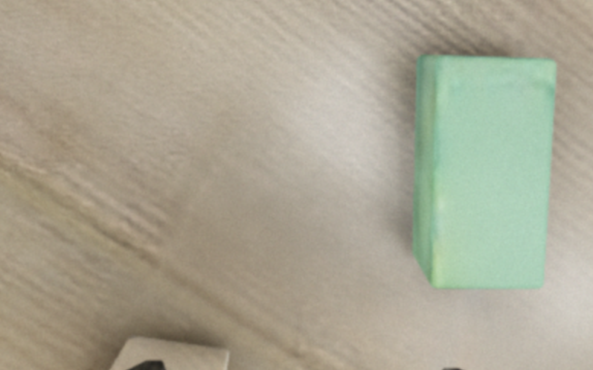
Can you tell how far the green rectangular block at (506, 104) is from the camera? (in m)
0.173 metres, roughly.
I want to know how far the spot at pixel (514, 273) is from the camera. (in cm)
I'd say 18.1 centimetres.
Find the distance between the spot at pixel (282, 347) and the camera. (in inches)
8.5 inches or so.
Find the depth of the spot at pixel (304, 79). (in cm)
It's about 20.1 centimetres away.
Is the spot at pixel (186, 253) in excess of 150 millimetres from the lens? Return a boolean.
true
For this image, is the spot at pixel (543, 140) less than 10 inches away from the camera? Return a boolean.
true
